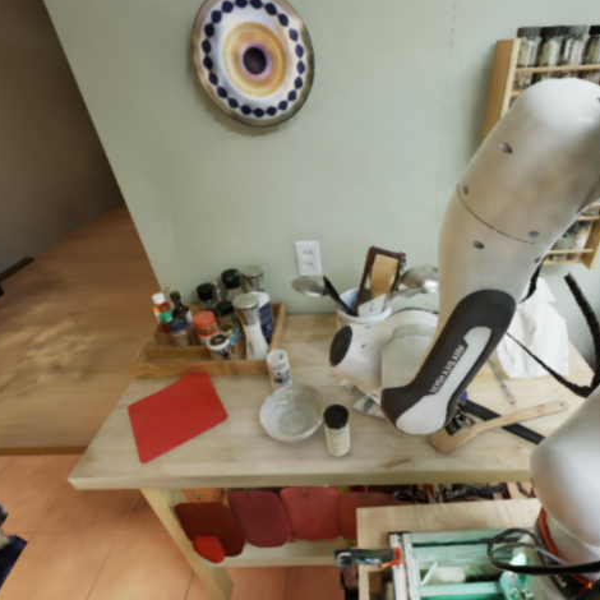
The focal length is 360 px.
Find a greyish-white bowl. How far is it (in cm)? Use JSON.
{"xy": [277, 418], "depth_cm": 81.5}
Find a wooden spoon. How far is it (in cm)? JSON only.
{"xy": [446, 442], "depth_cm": 75.2}
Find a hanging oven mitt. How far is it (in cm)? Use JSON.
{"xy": [305, 517], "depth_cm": 88.5}
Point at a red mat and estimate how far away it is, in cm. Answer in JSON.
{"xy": [197, 402], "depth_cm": 87.1}
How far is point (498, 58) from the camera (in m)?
0.753
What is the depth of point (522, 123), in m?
0.274
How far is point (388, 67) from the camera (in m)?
0.790
